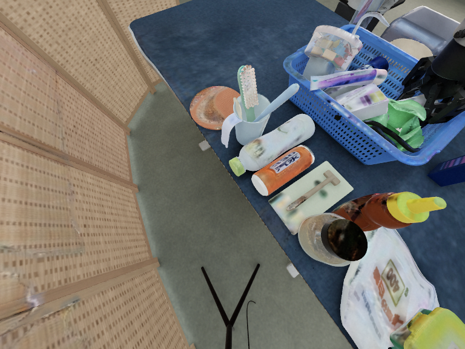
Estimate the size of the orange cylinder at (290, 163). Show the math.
Physical span ≈ 14.6 cm
Edge pixels: (255, 188), (311, 150)
Apparent span = √((311 - 255)² + (188 - 150)²) = 68 px
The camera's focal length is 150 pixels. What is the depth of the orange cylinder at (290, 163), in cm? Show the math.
Distance from the camera = focal length · physical span / apparent span = 150 · 14.6 / 68 = 32.2 cm
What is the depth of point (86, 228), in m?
0.589
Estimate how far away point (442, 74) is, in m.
0.273
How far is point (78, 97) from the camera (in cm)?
84.4
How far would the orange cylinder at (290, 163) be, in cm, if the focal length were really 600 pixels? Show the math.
Distance from the camera = focal length · physical span / apparent span = 600 · 14.6 / 68 = 128.8 cm
